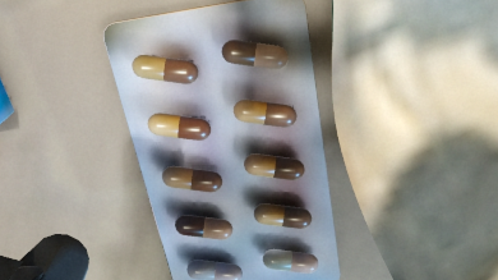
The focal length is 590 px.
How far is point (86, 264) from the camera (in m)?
0.104
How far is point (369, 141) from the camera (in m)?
0.135
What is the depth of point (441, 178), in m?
0.145
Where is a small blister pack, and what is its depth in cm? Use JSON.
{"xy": [215, 168], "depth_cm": 17.8}
